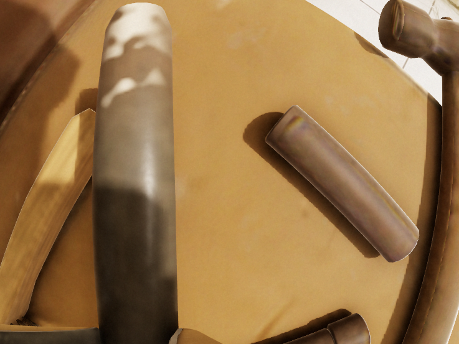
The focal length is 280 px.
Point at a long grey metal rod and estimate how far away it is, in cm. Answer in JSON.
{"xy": [137, 148], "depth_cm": 5.6}
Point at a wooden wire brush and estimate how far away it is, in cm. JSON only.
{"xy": [62, 183], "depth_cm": 10.1}
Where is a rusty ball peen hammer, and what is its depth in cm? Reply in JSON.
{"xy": [454, 62], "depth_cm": 8.4}
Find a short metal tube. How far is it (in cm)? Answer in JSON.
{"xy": [341, 178], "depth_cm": 9.1}
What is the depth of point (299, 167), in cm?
10.0
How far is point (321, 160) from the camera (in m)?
0.093
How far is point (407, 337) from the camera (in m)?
0.089
